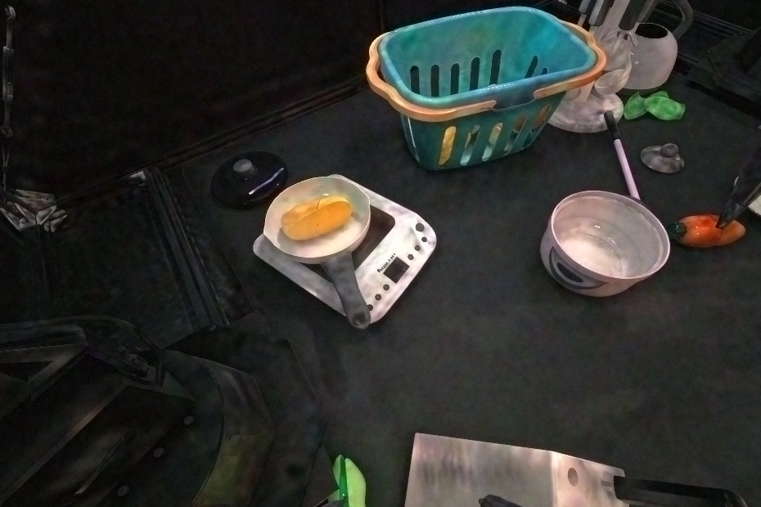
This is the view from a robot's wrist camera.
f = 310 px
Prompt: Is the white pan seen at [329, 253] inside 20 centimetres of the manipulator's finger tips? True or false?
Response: false

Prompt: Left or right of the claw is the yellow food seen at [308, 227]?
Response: left

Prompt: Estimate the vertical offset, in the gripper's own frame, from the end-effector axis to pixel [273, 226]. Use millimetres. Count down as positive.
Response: -141

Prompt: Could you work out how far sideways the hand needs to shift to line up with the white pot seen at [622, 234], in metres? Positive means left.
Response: -0.262

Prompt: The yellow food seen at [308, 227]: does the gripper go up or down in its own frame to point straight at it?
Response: up

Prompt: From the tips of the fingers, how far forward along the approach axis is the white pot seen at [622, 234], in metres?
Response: 0.257

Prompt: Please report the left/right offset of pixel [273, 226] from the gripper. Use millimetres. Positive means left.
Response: 149

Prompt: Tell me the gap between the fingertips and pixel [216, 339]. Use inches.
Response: 10.3

